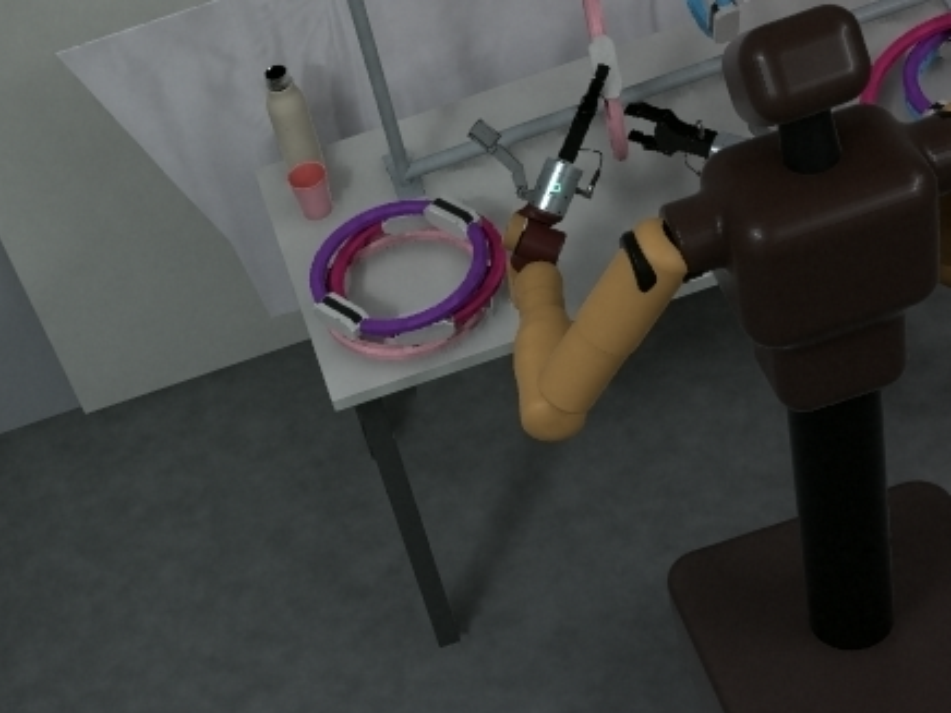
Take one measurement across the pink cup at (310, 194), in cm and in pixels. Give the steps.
True size: about 9.5 cm
Opposite edges: (304, 163), (316, 220)
Size in the image = sqrt((316 - 304)^2 + (220 - 163)^2) = 58 px
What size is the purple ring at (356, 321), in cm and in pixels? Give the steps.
True size: about 27.9 cm
Opposite edges: (309, 282), (488, 252)
Size in the image = sqrt((488 - 309)^2 + (282 - 252)^2) = 181 px
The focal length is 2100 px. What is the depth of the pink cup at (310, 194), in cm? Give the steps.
Depth = focal length * true size / size in the image = 2100 * 9.5 / 58 = 344.0 cm
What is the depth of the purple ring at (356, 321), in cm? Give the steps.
Depth = focal length * true size / size in the image = 2100 * 27.9 / 181 = 323.7 cm
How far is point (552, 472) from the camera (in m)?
3.936
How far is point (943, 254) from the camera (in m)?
2.828
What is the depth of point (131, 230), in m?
4.010
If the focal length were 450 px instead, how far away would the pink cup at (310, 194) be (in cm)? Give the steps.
Depth = focal length * true size / size in the image = 450 * 9.5 / 58 = 73.7 cm
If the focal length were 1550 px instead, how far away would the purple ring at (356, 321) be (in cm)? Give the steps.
Depth = focal length * true size / size in the image = 1550 * 27.9 / 181 = 238.9 cm
